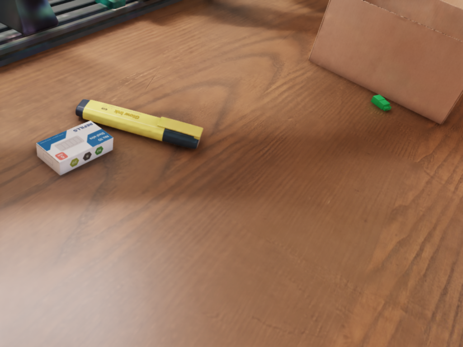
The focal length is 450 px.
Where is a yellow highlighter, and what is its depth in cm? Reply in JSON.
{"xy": [144, 127], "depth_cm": 40.2}
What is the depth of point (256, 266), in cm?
32.8
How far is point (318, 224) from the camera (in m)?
0.376
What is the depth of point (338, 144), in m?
0.472
